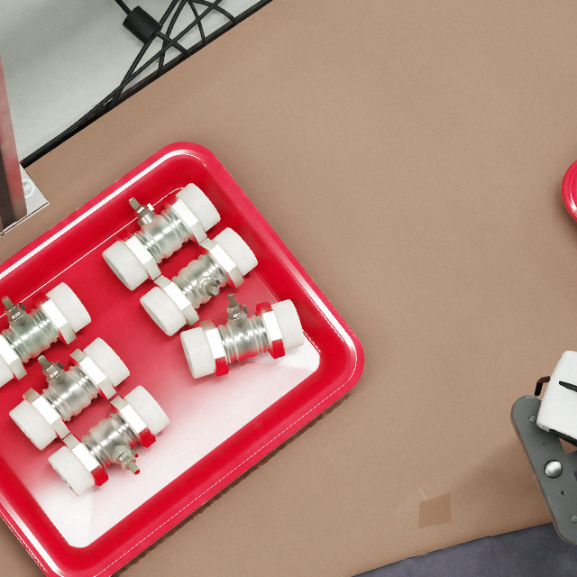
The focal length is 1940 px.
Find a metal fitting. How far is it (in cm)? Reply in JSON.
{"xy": [92, 372], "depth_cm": 163.2}
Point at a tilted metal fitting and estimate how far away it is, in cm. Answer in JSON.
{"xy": [238, 331], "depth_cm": 165.8}
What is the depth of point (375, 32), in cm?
177.0
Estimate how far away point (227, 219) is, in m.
1.705
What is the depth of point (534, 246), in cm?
175.0
